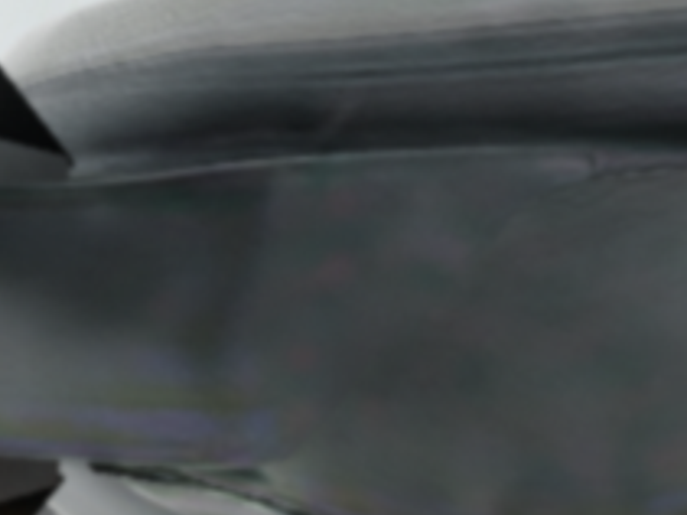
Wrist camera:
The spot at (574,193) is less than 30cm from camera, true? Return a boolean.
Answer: true
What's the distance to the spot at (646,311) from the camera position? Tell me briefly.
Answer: The camera is 11.1cm from the spot at (646,311).
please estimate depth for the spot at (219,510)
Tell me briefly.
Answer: Estimated at 15.6cm.
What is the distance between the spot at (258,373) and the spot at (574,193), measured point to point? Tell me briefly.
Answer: I'd say 3.8cm.
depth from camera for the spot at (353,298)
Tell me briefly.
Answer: Roughly 12.6cm.
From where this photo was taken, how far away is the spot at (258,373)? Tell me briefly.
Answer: I'd say 13.0cm.
